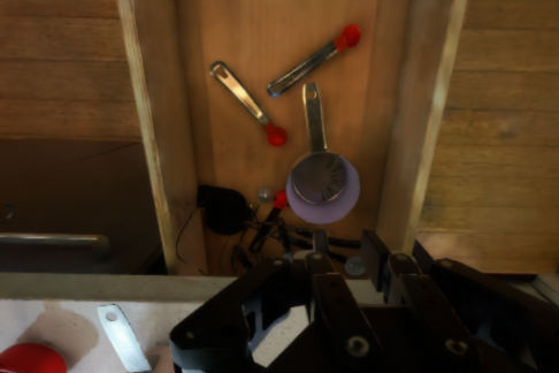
Range to the red measuring spoon @ <323, 53>, in centimeters?
27.5 centimetres
Between the spot at pixel <275, 106> and the spot at pixel <53, 334>, which sits closer to the tool tip?
The spot at pixel <275, 106>
The spot at pixel <238, 144> is to the right of the end effector, true? Reply YES or NO.
NO
Give the two-axis move, ignoring depth, that centers the gripper on the red measuring spoon @ <323, 53>. (in centimeters)
Left 0.3 centimetres, up 14.6 centimetres
tcp to the spot at pixel <238, 144> along the approach axis, how far
(in centimeters)
17.0 centimetres
